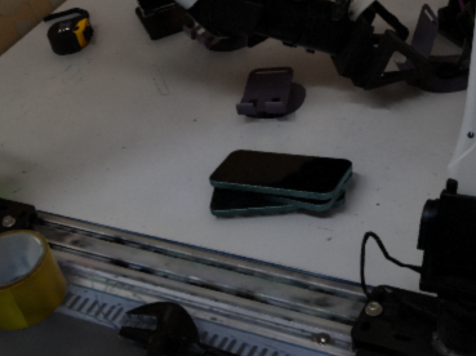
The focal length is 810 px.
Q1. How far from the camera would you say the black adjustable wrench is in cm? A rough figure will do. Answer in a sentence.
A1. The black adjustable wrench sits about 75 centimeters away.

Q2. How wide is the purple-grey phone stand at pixel <288, 98> where the fingers would close on it in cm? A rough figure will do. Answer in a sentence.
A2. My estimate is 8 centimeters.

Q3. What depth does the camera see the black phone at pixel <227, 205> at in cm? A rough figure will do. Tell me briefly.
A3. 87 centimeters, roughly.

Q4. Can you tell me whether the yellow tape roll at pixel <31, 252> or the purple-grey phone stand at pixel <288, 98> is closer to the camera? Tell me briefly.
A4. Closer: the yellow tape roll

